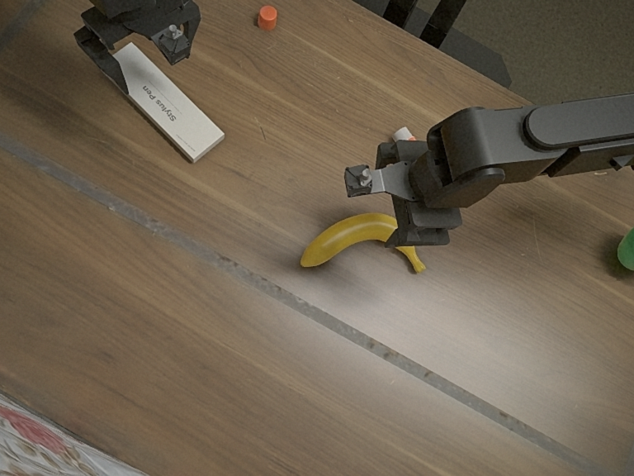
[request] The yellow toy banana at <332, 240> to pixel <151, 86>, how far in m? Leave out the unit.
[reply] 0.33
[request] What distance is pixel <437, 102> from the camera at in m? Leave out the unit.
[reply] 0.95
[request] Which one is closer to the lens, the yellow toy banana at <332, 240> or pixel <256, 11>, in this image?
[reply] yellow toy banana at <332, 240>
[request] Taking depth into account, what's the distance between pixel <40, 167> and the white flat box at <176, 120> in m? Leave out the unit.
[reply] 0.19
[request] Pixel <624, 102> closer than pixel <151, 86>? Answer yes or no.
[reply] yes
